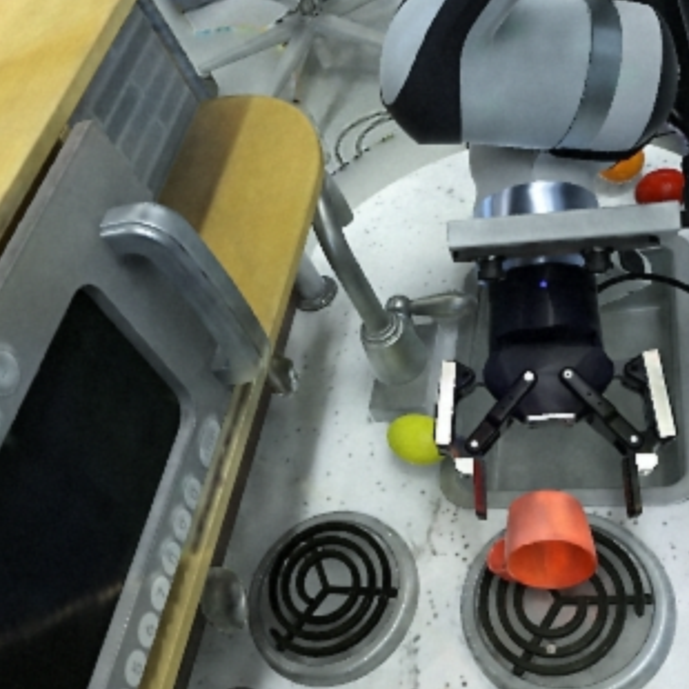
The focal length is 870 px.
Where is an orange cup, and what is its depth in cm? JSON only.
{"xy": [543, 530], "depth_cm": 52.6}
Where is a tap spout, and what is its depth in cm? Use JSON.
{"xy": [341, 254], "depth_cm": 63.0}
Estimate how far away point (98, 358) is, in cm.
36.9
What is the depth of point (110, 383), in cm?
37.5
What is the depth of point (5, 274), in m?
0.32
